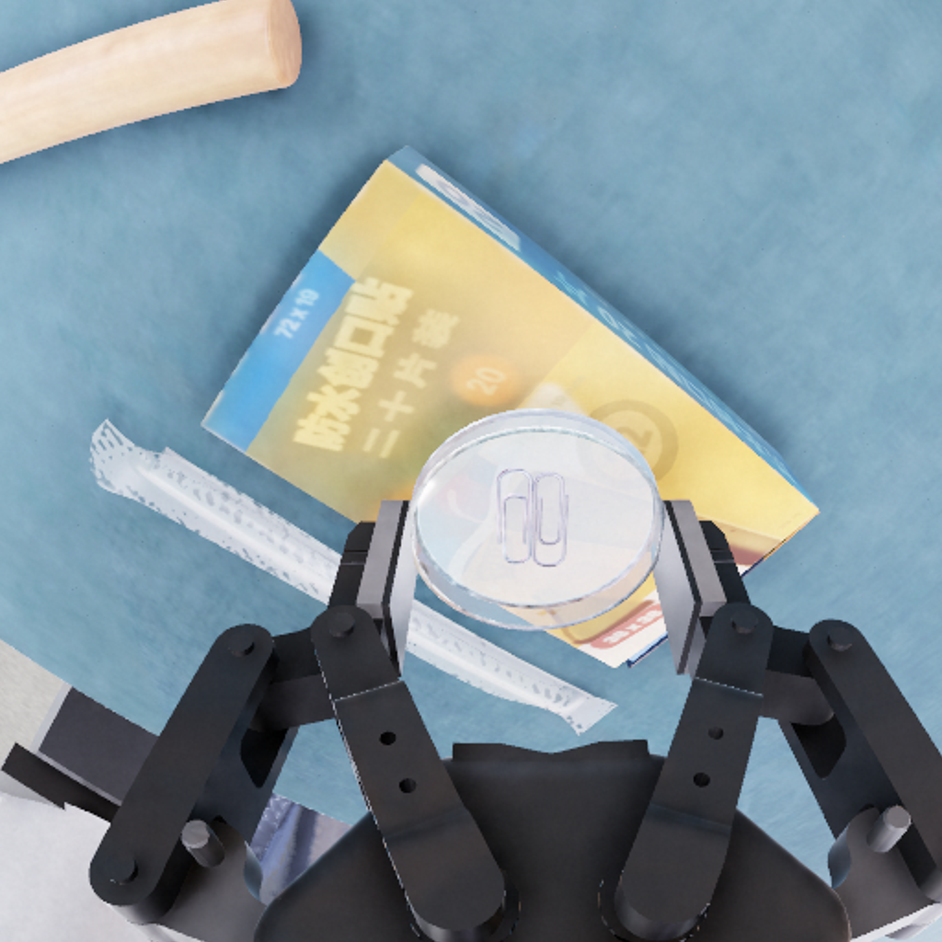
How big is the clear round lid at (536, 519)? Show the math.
Physical size ≈ 6.2 cm
Edge pixels: (408, 519), (664, 519)
Size in pixels = 664 - 408 = 256 px
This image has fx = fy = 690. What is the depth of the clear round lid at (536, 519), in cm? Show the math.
Depth = focal length * physical size / size in pixels = 690 * 6.2 / 256 = 16.7 cm
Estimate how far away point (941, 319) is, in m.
0.18
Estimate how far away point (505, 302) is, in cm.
15.2
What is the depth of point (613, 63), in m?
0.15
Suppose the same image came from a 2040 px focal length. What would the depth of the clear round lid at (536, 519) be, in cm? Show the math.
Depth = focal length * physical size / size in pixels = 2040 * 6.2 / 256 = 49.4 cm
